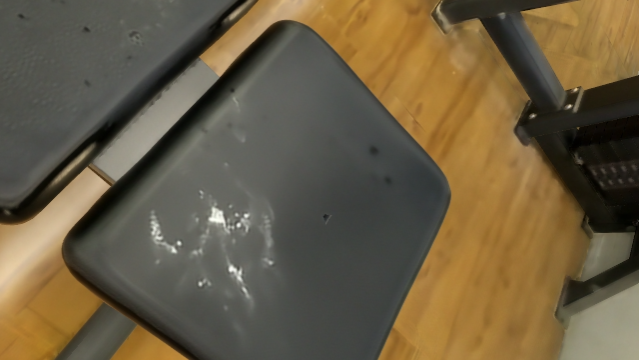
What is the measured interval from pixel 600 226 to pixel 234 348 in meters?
1.498

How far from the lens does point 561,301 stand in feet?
4.171

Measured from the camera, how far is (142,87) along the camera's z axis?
0.247 m

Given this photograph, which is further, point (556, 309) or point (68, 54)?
point (556, 309)

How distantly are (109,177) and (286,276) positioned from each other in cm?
13.6

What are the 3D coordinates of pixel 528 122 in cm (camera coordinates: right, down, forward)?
(60.1, -16.5, 122.4)

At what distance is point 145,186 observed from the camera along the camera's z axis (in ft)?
0.791

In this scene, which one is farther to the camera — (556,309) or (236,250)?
(556,309)

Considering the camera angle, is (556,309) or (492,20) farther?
(556,309)

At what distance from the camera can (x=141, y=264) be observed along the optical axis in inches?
9.10

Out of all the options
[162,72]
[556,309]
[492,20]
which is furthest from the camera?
[556,309]

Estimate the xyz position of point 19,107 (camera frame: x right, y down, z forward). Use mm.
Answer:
(-150, -36, 213)

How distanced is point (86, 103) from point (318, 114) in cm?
14.8

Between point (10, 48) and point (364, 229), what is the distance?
23.7cm

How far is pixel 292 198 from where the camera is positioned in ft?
0.935

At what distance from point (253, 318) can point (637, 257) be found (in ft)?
4.484

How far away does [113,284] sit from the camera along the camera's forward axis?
225 mm

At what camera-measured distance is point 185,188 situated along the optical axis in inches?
9.87

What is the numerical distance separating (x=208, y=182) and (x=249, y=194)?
27mm

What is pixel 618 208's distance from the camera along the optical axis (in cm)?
135.8

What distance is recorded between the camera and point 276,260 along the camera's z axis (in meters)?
0.272

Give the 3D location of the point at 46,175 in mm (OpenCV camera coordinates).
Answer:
(-138, -2, 214)

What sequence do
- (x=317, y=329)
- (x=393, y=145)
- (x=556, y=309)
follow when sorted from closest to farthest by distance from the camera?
(x=317, y=329)
(x=393, y=145)
(x=556, y=309)
